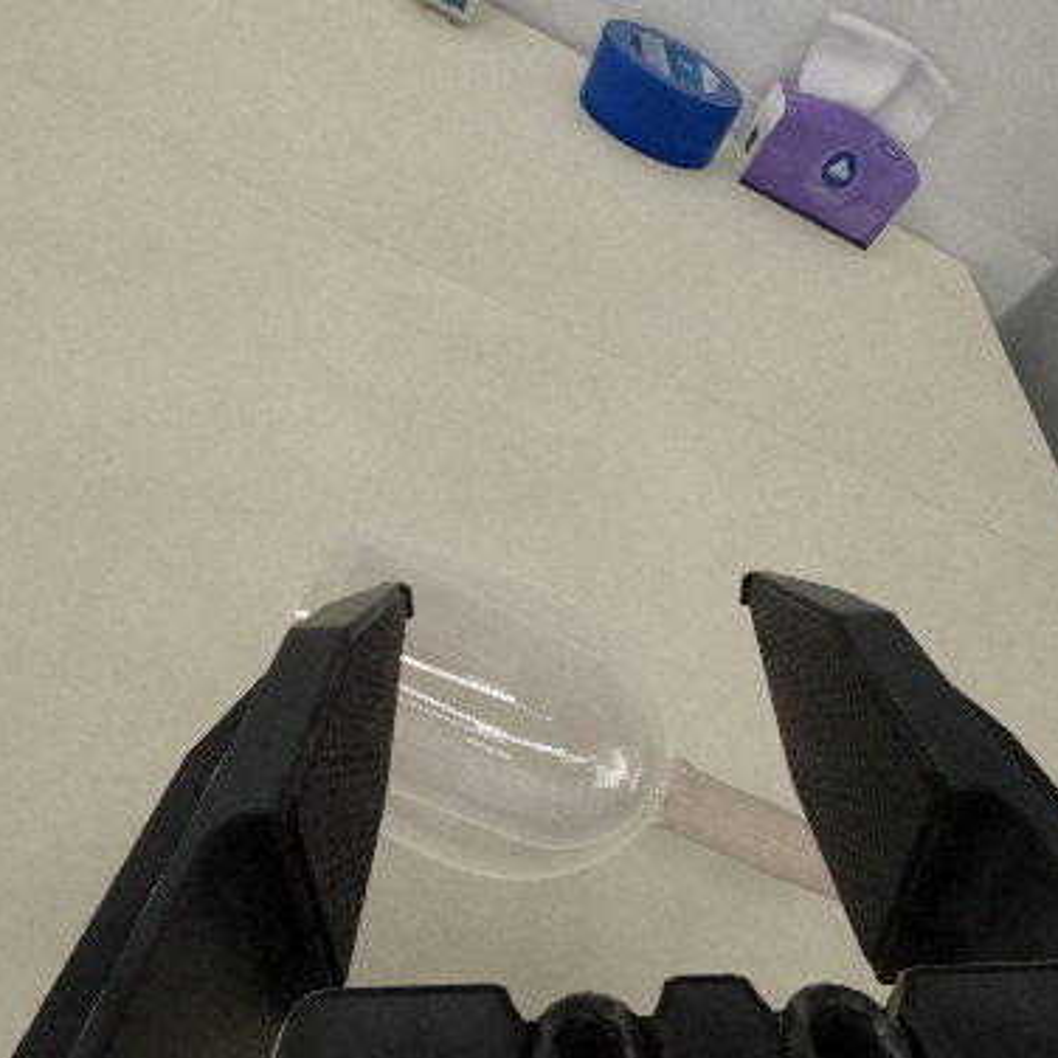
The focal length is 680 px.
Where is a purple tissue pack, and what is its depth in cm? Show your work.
Pixel: (814, 133)
Opposite edges: (771, 84), (914, 161)
Span in pixels = √((914 - 771)² + (161 - 84)²) = 162 px
Actual span ≈ 13.2 cm
Depth = focal length × actual span / span in pixels = 680 × 13.2 / 162 = 55.4 cm
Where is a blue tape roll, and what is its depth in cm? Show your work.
Pixel: (673, 97)
Opposite edges: (589, 62), (728, 131)
Span in pixels = √((728 - 589)² + (131 - 62)²) = 155 px
Actual span ≈ 11.4 cm
Depth = focal length × actual span / span in pixels = 680 × 11.4 / 155 = 50.0 cm
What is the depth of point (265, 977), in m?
0.061
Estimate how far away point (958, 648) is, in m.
0.307
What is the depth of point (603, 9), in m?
0.566
